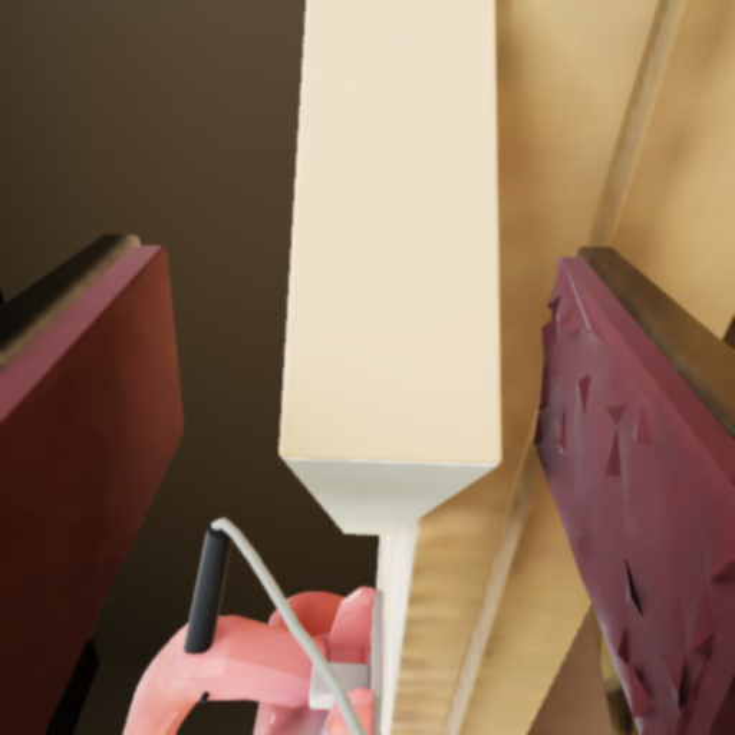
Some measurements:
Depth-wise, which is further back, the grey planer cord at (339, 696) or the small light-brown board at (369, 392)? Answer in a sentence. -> Of the pair the grey planer cord at (339, 696) and the small light-brown board at (369, 392), the one farther out is the grey planer cord.
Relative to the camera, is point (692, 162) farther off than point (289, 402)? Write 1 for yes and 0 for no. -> 1
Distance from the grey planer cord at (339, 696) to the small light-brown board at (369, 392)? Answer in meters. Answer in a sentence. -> Measured point to point, the small light-brown board at (369, 392) and the grey planer cord at (339, 696) are 0.234 meters apart.
